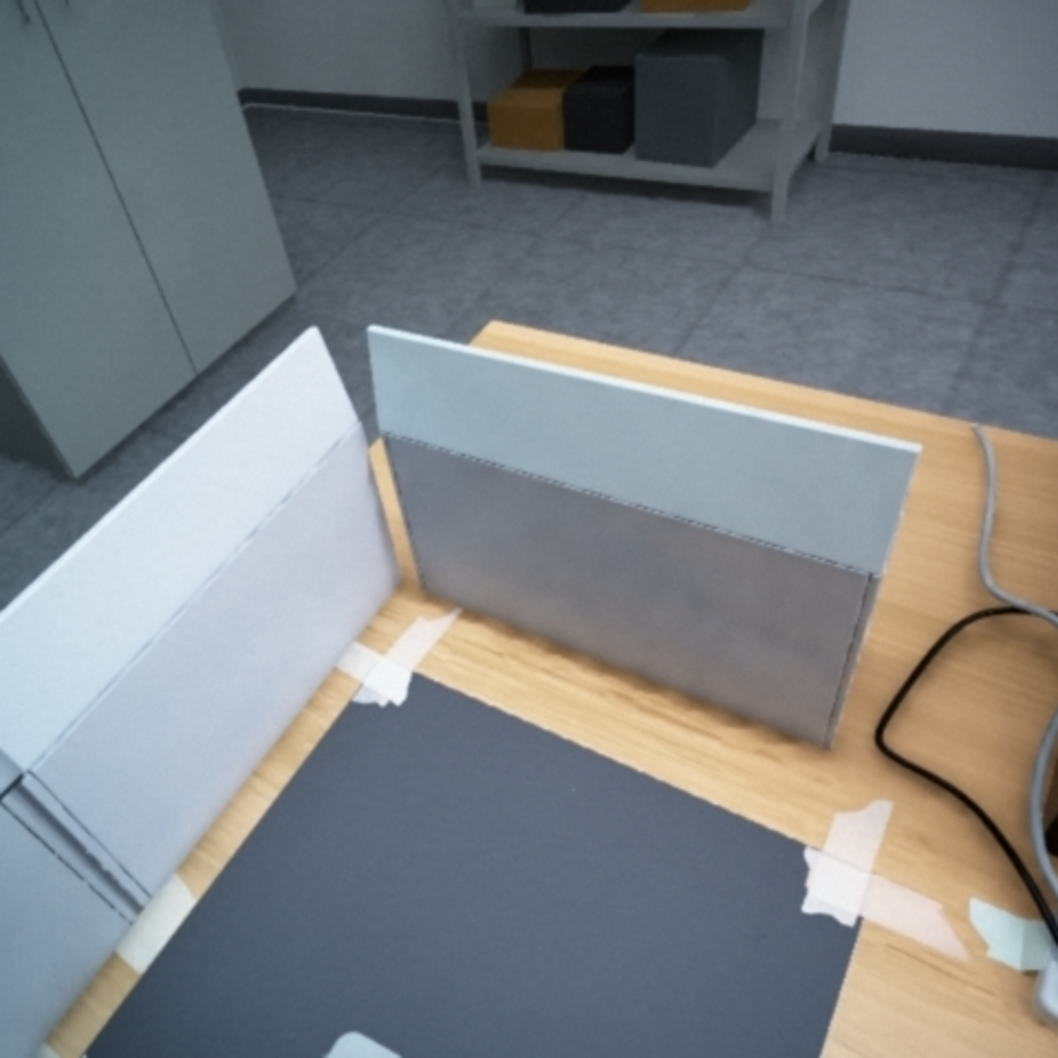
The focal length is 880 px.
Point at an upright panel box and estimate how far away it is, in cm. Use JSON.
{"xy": [728, 567], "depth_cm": 56.5}
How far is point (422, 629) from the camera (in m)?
0.78
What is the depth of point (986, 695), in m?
0.64
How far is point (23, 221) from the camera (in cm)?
189.2
